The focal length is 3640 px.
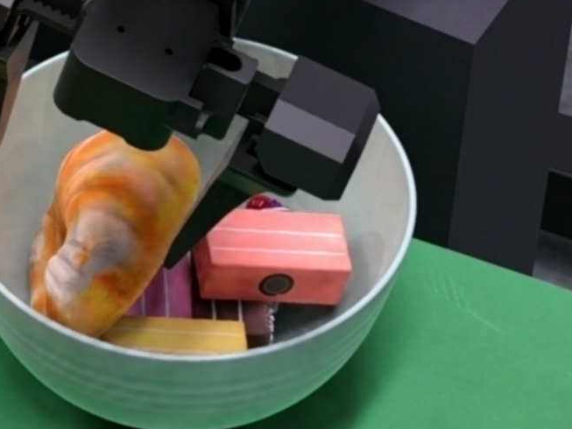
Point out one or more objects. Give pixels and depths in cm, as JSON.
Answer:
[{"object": "reddish pink cake", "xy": [294, 243], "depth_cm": 159.3}]

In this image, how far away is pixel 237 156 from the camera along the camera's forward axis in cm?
143.2

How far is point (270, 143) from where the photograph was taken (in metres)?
1.415

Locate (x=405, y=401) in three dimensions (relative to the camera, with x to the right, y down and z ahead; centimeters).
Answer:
(5.3, 8.3, 161.2)

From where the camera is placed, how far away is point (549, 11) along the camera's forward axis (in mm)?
1886

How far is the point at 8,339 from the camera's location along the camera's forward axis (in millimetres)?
1543

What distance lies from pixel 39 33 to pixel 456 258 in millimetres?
1046

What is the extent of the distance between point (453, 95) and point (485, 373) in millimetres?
225

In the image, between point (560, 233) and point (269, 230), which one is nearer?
point (269, 230)

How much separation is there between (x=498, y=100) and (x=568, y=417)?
0.293 m

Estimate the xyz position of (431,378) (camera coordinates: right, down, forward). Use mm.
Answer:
(65, 73, 1622)

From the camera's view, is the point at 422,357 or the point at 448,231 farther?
the point at 448,231

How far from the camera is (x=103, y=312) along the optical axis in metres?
1.535

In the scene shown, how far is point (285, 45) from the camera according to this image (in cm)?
184.6

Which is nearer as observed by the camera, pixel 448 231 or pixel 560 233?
pixel 448 231

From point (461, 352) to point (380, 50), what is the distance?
0.233 m

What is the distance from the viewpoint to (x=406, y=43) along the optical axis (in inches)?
70.99

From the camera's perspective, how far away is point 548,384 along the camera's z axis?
162.3 centimetres
